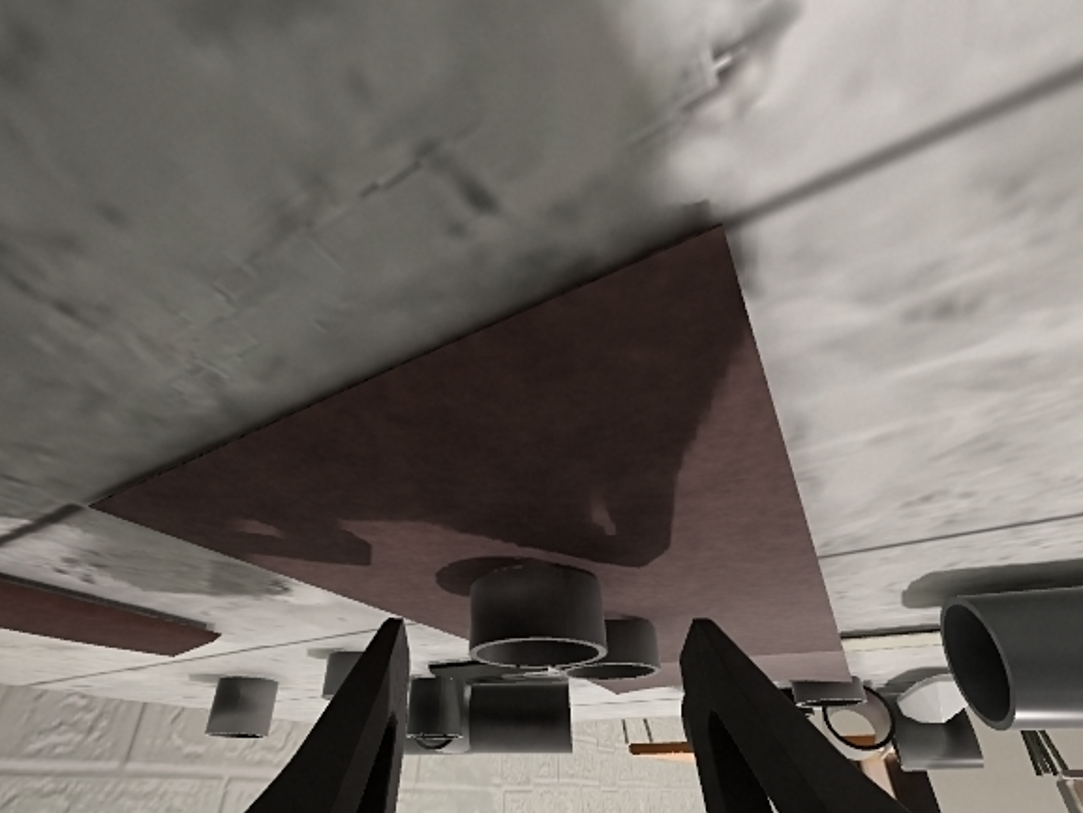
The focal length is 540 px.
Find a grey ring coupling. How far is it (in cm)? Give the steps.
Position in the image: (564, 607)
Edges: (469, 617), (604, 617)
Span in pixels = 604 − 469 = 135 px
Physical span ≈ 2.8 cm
Distance from the camera = focal length × physical span ÷ span in pixels = 540 × 2.8 ÷ 135 = 11.2 cm
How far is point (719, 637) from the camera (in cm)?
9.1
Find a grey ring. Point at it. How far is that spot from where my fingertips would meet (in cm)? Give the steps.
Where the fingertips would meet: pixel (546, 638), depth ≈ 10.3 cm
Grey ring: pixel (243, 703), depth ≈ 22.7 cm
Ahead = object depth − fingertip depth = 22.7 − 10.3 = 12.4 cm
Right of the fingertips ≈ -11.7 cm
Down from the fingertips ≈ 6.7 cm
Total distance = √(ahead² + right² + down²) = √(12.4² + (-11.7)² + 6.7²) = 18.3 cm
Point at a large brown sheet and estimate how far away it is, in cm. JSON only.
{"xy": [436, 475], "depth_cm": 8.0}
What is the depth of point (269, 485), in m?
0.08
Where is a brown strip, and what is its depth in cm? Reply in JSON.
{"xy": [19, 603], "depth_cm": 12.7}
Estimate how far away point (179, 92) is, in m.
0.04
